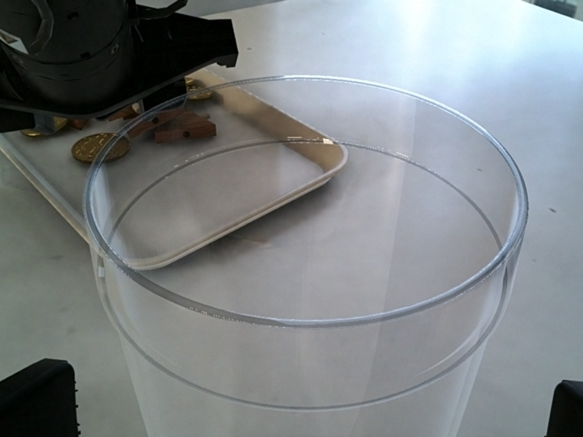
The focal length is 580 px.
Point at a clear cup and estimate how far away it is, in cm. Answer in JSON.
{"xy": [314, 258], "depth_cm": 18.4}
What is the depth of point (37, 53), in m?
0.21
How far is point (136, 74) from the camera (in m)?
0.30
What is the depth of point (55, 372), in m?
0.11
